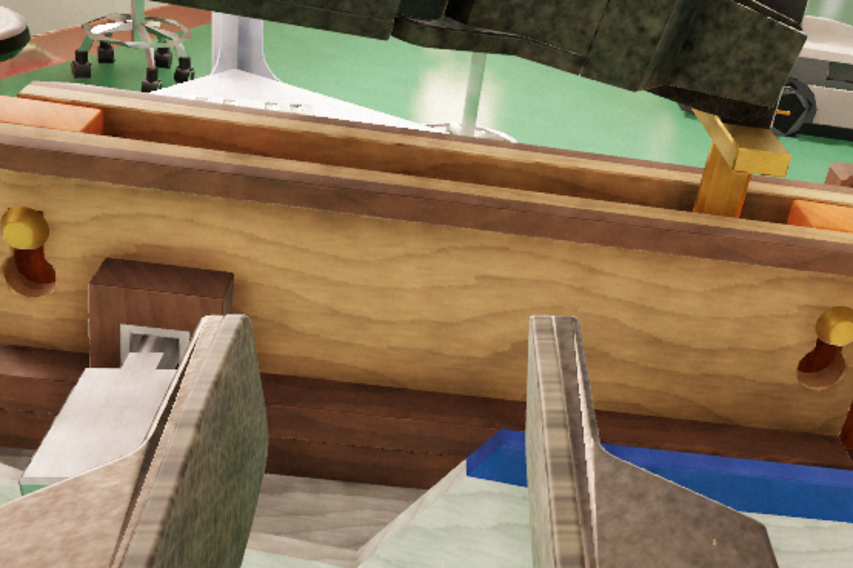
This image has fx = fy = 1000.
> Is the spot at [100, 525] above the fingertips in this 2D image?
no
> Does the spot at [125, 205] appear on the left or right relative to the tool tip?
left
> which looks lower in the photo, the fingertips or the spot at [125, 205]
the fingertips
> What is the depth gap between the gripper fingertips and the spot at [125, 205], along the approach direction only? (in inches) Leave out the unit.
3.0
